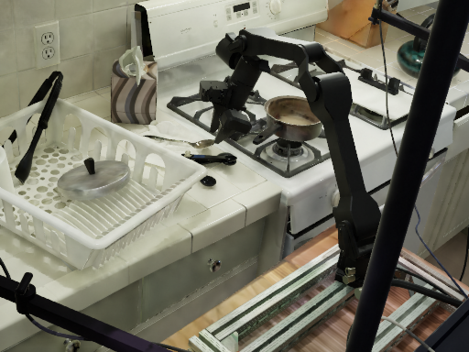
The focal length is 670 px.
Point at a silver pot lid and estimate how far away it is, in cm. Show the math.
Position in the image: (70, 186)
Edge pixels: (57, 186), (130, 168)
Size in the image = √((130 − 57)² + (186 − 168)²) = 75 px
Physical size ≈ 15.2 cm
Distance from the camera = focal length × physical size / size in the image = 670 × 15.2 / 75 = 135.8 cm
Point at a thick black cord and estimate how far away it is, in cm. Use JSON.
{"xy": [396, 282], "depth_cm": 126.2}
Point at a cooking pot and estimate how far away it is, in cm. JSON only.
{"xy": [292, 118], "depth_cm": 178.0}
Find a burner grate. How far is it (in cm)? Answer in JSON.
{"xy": [321, 158], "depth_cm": 165.8}
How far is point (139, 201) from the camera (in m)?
1.412
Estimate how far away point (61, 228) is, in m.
1.162
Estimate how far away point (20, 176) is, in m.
1.405
